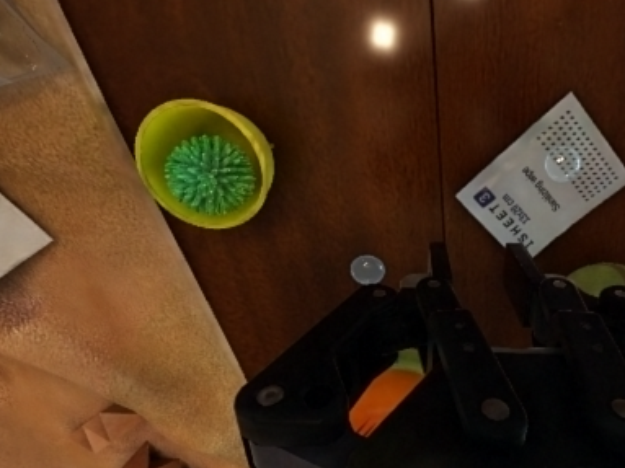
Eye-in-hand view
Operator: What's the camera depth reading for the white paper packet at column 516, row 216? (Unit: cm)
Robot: 18.6 centimetres
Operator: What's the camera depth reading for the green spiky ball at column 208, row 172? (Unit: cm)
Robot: 20.0 centimetres
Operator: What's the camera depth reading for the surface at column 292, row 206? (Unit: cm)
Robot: 22.8 centimetres
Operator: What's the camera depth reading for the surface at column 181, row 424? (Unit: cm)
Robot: 29.7 centimetres
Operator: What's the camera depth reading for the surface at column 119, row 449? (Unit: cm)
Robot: 34.3 centimetres
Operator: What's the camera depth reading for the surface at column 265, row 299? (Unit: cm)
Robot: 26.0 centimetres
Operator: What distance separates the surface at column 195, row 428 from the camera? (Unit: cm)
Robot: 29.7 centimetres
